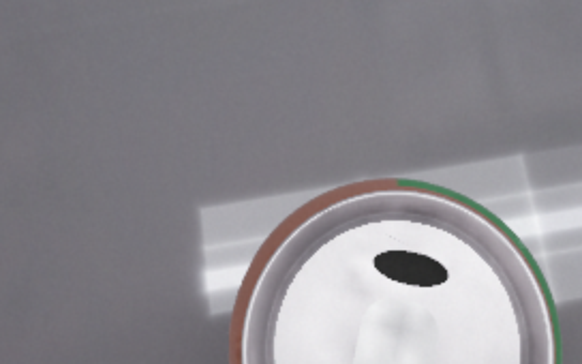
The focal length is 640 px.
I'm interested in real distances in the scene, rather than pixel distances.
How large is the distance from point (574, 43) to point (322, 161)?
0.112 meters

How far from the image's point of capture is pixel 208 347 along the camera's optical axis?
23.7cm

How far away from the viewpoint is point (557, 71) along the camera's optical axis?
0.241 metres

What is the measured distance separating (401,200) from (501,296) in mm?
25

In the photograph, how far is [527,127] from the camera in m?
0.238

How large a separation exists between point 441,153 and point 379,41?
0.172ft

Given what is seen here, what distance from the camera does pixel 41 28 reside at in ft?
0.901

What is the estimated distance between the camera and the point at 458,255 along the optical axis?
0.116 metres

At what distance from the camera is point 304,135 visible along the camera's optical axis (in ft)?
0.818

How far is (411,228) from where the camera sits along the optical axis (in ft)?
0.389

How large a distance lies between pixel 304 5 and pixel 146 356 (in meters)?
0.147

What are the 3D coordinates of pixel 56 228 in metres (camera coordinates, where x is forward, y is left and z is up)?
(0.255, 0.086, -0.017)

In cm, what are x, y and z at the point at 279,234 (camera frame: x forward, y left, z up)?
(12.8, 0.2, -1.0)

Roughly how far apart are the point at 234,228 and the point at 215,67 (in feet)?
0.215

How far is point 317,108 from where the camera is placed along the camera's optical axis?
251 mm

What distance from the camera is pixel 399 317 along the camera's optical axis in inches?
4.48

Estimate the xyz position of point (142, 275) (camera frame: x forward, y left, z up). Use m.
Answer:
(0.246, 0.053, -0.034)

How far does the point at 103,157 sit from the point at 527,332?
0.188m
